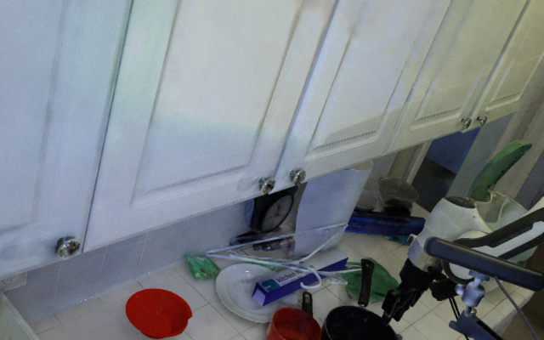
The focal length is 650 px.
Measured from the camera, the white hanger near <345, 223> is 188 centimetres away.
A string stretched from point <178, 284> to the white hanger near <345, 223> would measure 53 centimetres.
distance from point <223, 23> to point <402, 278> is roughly 89 centimetres
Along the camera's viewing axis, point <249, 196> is 113 centimetres out.
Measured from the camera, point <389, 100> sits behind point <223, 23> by 48 centimetres.
